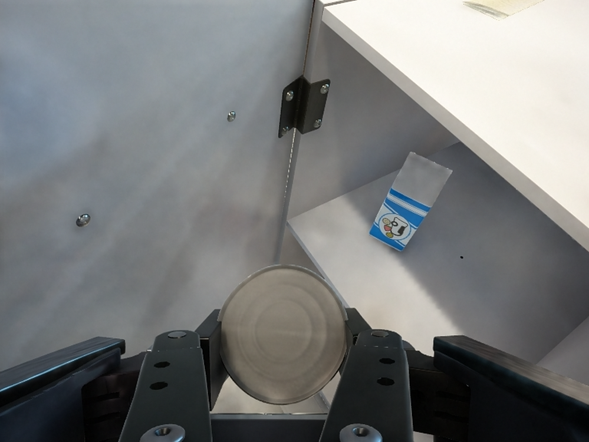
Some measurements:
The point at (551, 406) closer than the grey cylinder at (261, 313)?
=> yes
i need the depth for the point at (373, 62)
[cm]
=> Roughly 20.5 cm from the viewpoint.
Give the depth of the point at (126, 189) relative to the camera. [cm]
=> About 18.2 cm.
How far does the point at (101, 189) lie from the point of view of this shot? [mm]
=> I'd estimate 168 mm.
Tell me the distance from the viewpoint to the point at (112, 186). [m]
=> I'd estimate 0.173 m.
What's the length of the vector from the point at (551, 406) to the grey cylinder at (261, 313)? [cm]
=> ~8.2 cm
